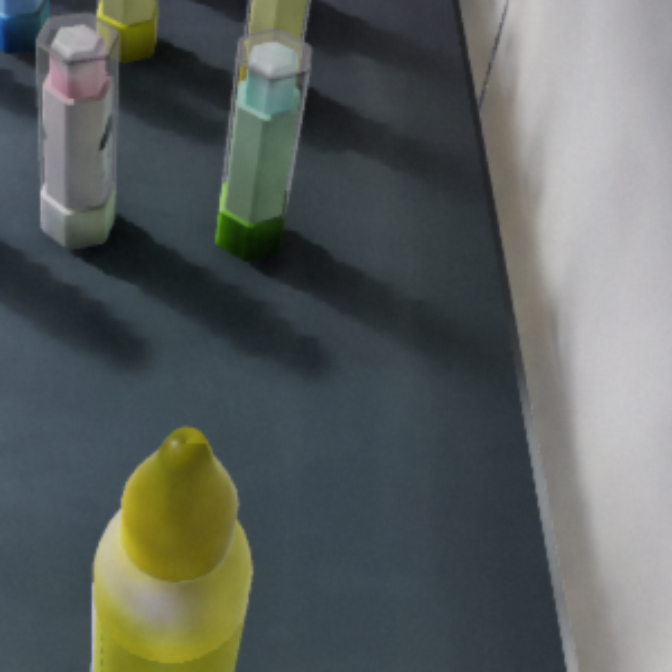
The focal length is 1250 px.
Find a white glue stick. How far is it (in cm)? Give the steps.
Pixel: (81, 48)
Edge pixels: (38, 131), (115, 131)
Apparent size = 115 - 38 = 77 px
Real size ~ 2.2 cm
Depth = focal length * real size / apparent size = 1250 * 2.2 / 77 = 35.7 cm
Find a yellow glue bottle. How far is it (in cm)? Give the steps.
Pixel: (182, 570)
Edge pixels: (92, 583), (250, 583)
Apparent size = 250 - 92 = 158 px
Real size ~ 2.8 cm
Depth = focal length * real size / apparent size = 1250 * 2.8 / 158 = 22.2 cm
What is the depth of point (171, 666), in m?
0.225
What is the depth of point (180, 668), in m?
0.226
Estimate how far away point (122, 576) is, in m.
0.217
